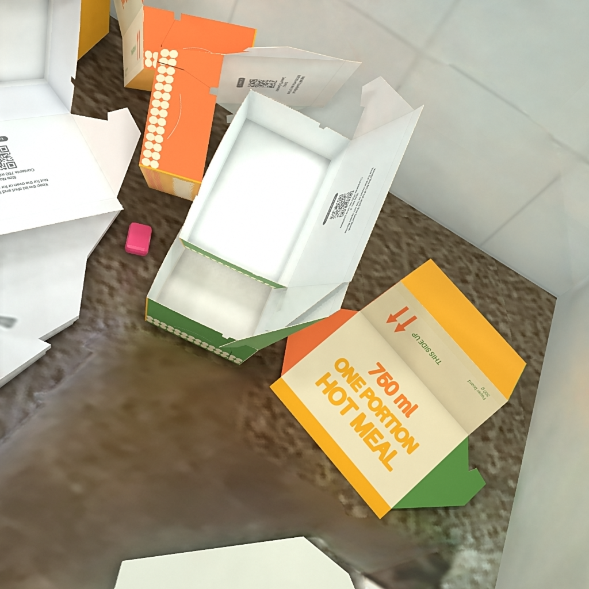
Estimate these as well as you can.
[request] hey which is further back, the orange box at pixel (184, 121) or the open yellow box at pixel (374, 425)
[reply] open yellow box
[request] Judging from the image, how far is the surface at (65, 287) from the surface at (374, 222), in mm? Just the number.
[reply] 290
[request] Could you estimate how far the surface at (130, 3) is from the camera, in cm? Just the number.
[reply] 65.9
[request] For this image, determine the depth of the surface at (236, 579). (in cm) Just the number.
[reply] 54.9
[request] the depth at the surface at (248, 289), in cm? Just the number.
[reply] 69.5
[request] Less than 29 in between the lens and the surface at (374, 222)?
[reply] Yes
